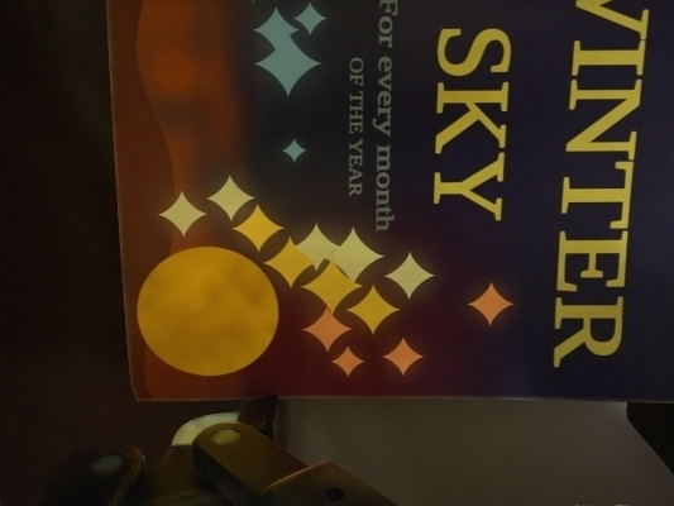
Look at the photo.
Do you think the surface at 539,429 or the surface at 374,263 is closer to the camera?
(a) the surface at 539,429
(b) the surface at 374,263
(b)
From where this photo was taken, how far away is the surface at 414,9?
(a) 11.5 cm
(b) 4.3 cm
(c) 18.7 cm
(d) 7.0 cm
(a)
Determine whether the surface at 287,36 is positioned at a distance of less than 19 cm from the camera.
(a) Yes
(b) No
(a)
